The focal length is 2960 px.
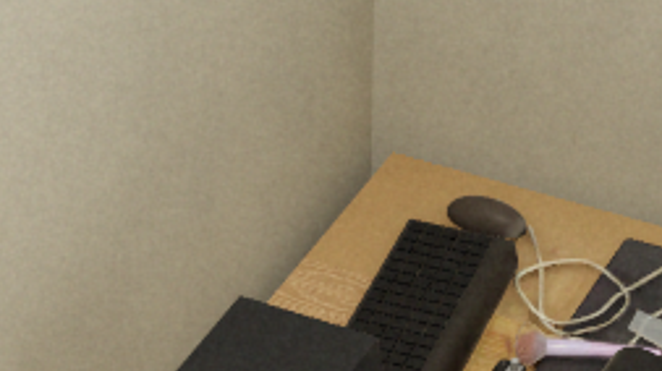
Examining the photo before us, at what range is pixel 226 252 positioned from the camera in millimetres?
3071

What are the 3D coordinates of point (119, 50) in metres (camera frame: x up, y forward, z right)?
(0.124, 2.716, -0.194)

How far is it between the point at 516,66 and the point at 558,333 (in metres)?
0.321

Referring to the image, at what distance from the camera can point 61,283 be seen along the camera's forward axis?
2.731 meters

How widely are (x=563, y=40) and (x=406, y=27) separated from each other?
0.188 meters

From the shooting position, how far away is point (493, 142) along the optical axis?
3300 mm

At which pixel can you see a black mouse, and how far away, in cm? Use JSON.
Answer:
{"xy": [464, 210], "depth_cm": 323.9}

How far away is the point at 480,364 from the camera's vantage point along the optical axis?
10.018 feet

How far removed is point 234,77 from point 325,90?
25.3cm

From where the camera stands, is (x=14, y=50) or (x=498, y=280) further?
(x=498, y=280)

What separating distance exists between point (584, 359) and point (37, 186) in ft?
2.281

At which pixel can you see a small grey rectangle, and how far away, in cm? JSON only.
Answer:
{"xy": [642, 327], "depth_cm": 309.0}

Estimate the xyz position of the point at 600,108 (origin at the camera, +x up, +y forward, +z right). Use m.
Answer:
(0.084, 3.210, 0.292)

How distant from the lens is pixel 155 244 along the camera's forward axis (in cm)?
290.2

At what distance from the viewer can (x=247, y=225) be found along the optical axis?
3.105m

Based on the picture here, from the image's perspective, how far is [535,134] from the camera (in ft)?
10.723

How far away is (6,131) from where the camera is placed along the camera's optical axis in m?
2.554

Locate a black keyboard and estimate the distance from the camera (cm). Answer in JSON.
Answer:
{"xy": [425, 359], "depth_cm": 303.2}
